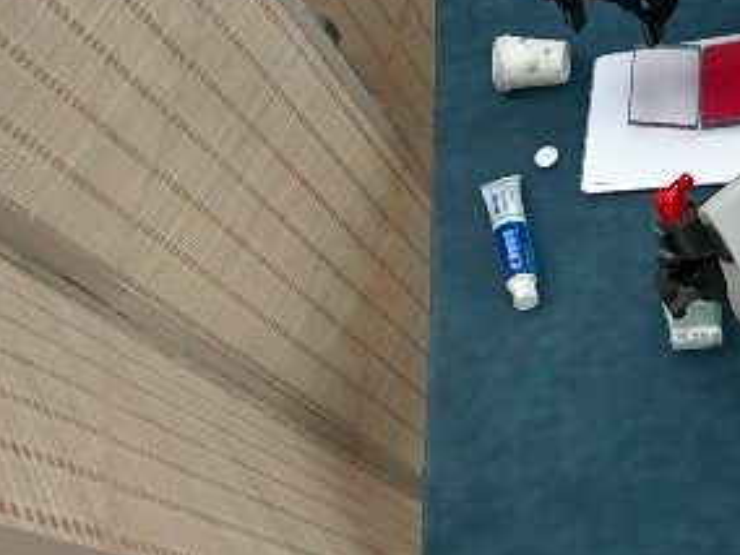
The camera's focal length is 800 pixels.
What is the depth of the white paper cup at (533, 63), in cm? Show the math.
True span: about 9.4 cm
Edges: (500, 63), (569, 63)
Apparent span = 569 - 500 = 69 px
Distance = focal length * true span / apparent span = 800 * 9.4 / 69 = 109.0 cm
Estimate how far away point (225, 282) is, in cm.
109.6
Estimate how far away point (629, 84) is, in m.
1.01
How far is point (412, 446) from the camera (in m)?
1.58
